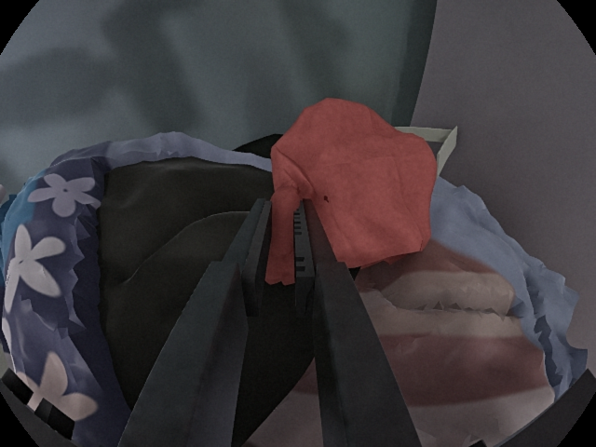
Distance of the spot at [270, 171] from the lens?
8.0in
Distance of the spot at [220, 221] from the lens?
4.5in
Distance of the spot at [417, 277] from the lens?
4.8in
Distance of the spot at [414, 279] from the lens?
4.8in
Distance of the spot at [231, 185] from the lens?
6.4in
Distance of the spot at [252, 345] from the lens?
3.7in
